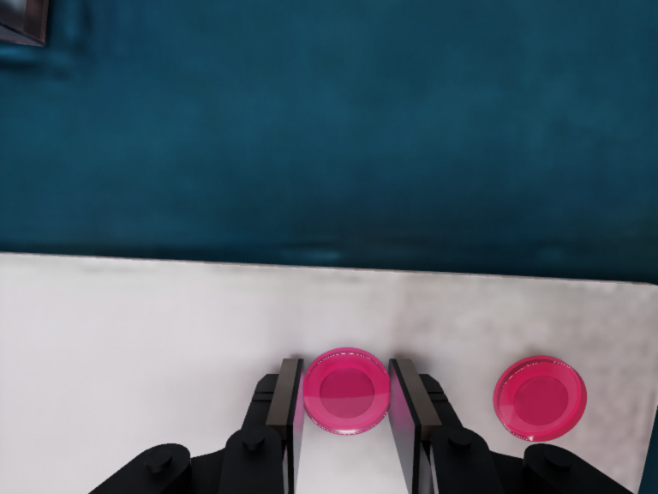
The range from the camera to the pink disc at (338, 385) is 12.2 cm.
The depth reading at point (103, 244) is 12.5 cm.
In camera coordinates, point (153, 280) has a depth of 12.4 cm.
